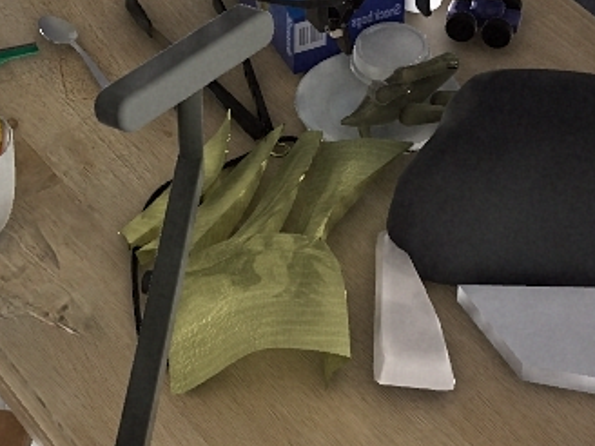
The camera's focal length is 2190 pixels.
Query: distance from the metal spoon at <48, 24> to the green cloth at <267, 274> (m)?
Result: In the real scene, the metal spoon at <48, 24> and the green cloth at <267, 274> are separated by 0.51 metres, point to point.
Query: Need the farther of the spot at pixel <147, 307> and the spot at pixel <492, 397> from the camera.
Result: Of the spot at pixel <147, 307> and the spot at pixel <492, 397>, the one with the larger depth is the spot at pixel <492, 397>.
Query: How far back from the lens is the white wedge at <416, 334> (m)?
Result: The z-distance from the camera to the white wedge at <416, 334> is 1.95 metres.
